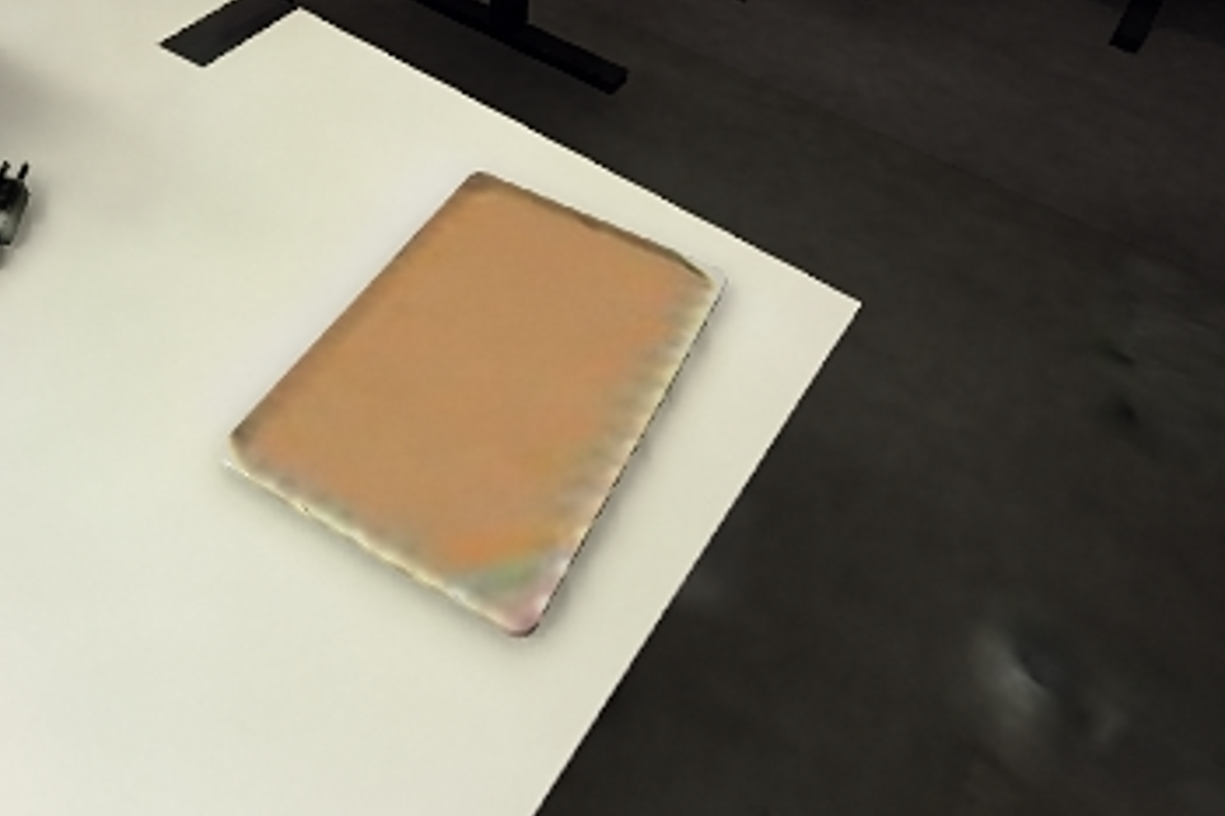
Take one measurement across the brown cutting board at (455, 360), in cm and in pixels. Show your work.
Actual span ≈ 19.0 cm
Edge pixels: (354, 300), (629, 462)
Span in pixels = sqrt((629 - 354)^2 + (462 - 300)^2) = 319 px
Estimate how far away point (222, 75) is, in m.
0.61
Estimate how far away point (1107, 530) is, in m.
1.28
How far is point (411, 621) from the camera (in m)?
0.38
